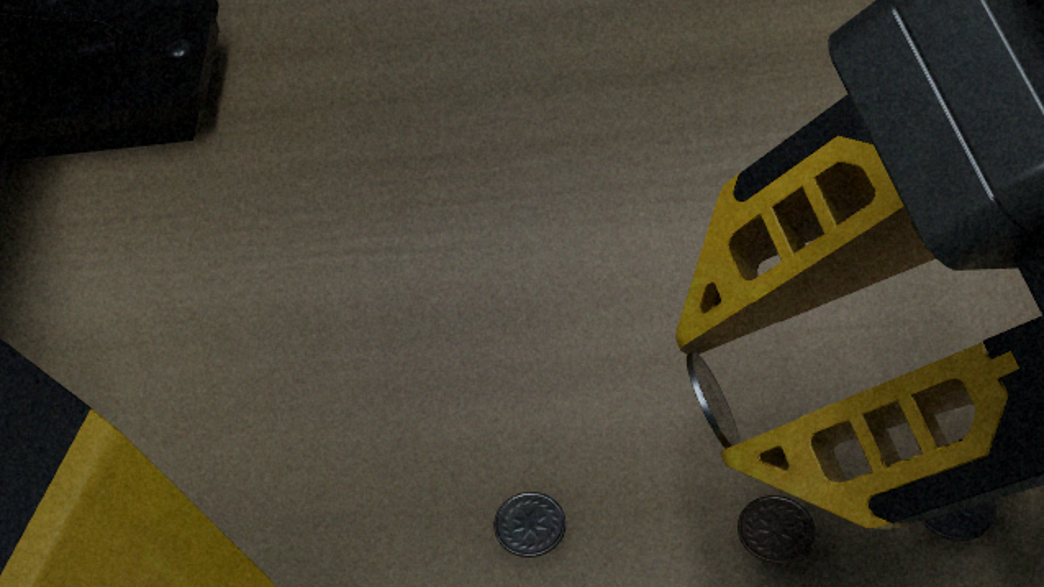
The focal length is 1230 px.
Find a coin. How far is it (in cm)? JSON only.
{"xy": [792, 532], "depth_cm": 39.6}
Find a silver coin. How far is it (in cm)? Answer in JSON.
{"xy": [697, 374], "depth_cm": 26.9}
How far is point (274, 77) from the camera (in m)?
0.579
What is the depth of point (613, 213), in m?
0.493
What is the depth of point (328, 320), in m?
0.485
